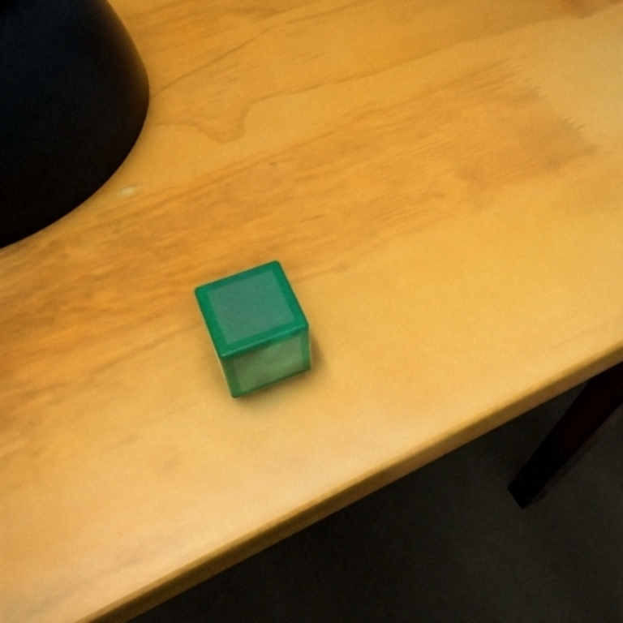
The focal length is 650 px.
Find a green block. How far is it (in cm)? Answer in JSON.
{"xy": [240, 326], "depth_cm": 19.2}
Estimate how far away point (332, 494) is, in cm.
19.6
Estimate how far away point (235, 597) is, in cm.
86.3
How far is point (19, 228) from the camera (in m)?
0.247
